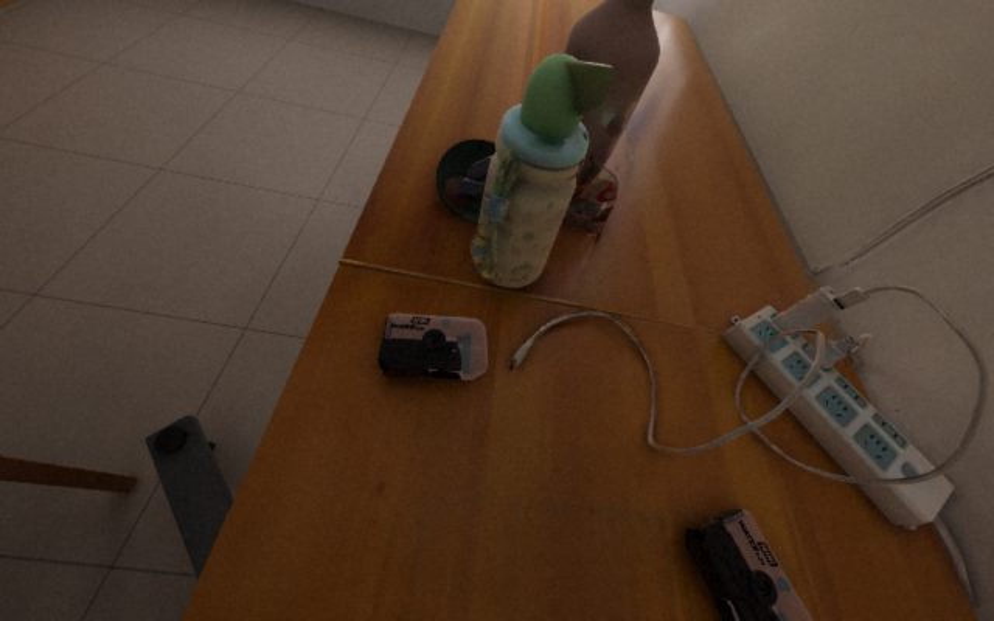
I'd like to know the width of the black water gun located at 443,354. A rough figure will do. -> 2 inches.
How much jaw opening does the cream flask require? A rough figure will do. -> 3 inches.
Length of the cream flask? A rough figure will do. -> 8 inches.
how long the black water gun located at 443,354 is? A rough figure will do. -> 4 inches.
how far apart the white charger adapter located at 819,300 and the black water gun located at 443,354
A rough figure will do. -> 15 inches.
